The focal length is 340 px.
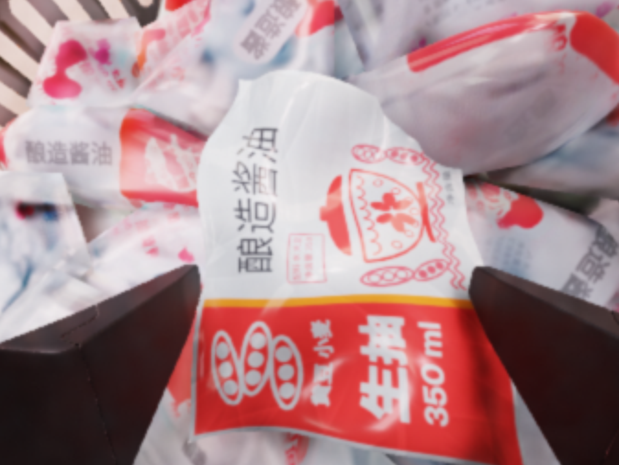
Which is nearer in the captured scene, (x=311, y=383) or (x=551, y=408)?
(x=551, y=408)

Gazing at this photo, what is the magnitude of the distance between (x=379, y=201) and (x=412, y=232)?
18mm

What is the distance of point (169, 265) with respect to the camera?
0.186 m

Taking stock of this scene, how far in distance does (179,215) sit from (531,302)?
0.169 metres

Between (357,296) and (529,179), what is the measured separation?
0.353 feet

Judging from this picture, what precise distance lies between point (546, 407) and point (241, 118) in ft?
0.431

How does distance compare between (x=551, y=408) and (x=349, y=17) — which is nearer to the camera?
(x=551, y=408)

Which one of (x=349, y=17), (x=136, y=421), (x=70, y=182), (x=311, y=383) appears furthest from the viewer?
(x=70, y=182)

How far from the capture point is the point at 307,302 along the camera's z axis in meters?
0.110

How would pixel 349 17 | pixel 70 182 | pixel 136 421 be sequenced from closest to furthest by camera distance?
pixel 136 421
pixel 349 17
pixel 70 182

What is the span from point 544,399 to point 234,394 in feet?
0.297

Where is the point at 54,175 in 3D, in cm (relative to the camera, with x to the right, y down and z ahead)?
(-13.3, -2.9, 17.1)

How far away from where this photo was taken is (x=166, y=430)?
0.126 m

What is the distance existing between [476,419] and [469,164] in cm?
9.1

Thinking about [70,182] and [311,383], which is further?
[70,182]

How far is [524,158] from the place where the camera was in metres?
0.140

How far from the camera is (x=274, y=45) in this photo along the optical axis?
0.166 metres

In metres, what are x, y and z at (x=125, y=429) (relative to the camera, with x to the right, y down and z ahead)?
(-0.039, 0.042, 0.070)

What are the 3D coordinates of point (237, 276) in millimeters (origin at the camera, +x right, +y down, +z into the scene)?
(-27, 17, 127)

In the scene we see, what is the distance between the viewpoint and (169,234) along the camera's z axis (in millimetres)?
189

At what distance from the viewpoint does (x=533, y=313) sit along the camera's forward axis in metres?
0.083

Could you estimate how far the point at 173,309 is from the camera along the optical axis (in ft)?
0.290

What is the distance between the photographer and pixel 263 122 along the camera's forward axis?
4.78 inches
